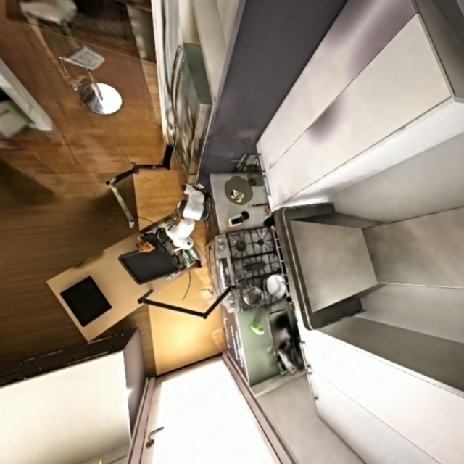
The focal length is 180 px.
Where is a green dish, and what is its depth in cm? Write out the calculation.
Pixel: (229, 188)
Edges: (228, 180), (248, 200)
Size in the image = √((248 - 228)² + (200 - 180)²) = 28 px
Actual size ≈ 29.5 cm
Depth = focal length × actual size / size in the image = 180 × 29.5 / 28 = 189.6 cm
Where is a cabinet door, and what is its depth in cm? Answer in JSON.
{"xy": [358, 126], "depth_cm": 78.2}
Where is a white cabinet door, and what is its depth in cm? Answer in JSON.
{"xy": [356, 428], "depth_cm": 100.7}
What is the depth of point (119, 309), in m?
1.634
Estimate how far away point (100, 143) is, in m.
2.583
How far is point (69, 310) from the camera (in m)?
1.528
